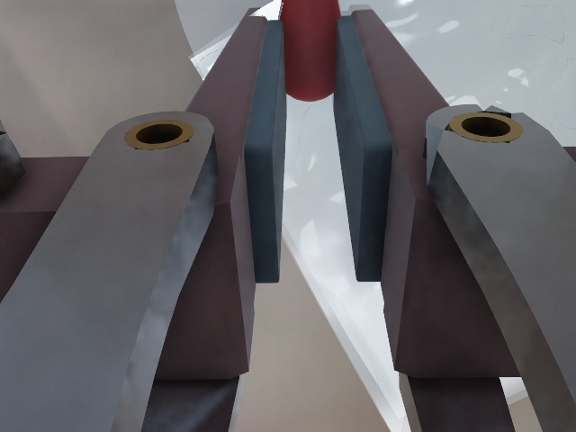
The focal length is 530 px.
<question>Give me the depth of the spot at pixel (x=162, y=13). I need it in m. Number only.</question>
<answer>0.13</answer>
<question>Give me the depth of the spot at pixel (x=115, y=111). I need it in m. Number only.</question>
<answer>0.14</answer>
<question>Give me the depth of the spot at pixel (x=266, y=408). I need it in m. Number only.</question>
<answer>0.20</answer>
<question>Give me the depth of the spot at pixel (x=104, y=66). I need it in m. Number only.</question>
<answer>0.13</answer>
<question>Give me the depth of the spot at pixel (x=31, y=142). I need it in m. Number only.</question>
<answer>0.15</answer>
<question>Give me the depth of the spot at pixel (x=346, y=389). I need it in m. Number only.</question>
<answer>0.19</answer>
